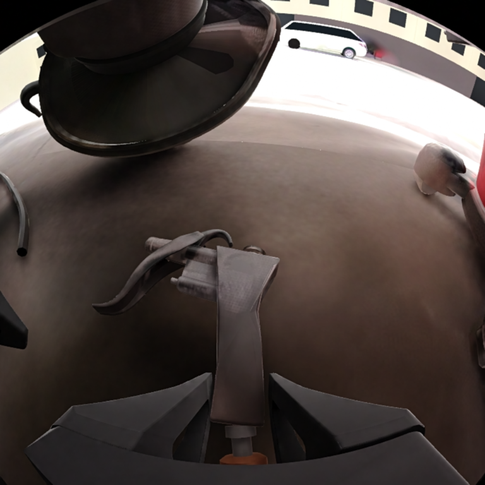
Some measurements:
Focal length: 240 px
fingers to the air hose at pixel (23, 238) forward along the gripper's axis: 10.3cm
the air hose at pixel (23, 238) left-right offset relative to the gripper: left 26.8cm
the air hose at pixel (23, 238) offset above or below gripper aim (wrist camera): up 7.3cm
